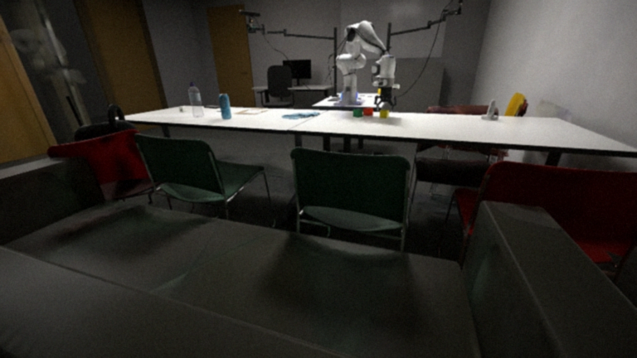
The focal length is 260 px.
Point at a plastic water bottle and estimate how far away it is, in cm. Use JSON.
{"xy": [196, 103], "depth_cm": 183.3}
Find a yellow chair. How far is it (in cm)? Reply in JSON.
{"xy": [514, 104], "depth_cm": 196.4}
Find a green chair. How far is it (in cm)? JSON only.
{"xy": [202, 173], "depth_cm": 124.4}
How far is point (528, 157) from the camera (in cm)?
209.7
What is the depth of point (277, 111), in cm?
208.6
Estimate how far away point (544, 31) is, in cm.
209.7
